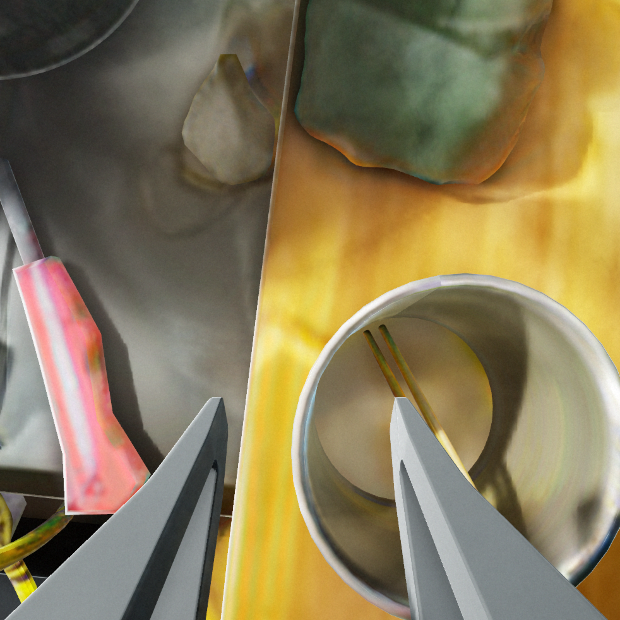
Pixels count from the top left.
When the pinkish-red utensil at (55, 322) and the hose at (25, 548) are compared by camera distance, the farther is the hose.
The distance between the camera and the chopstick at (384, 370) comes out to 23.0 cm.
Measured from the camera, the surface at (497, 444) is 24.4 cm away.
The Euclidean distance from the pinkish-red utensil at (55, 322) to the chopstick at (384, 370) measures 20.0 cm.
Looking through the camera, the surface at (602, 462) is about 18.0 cm away.
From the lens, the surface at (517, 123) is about 22.7 cm away.
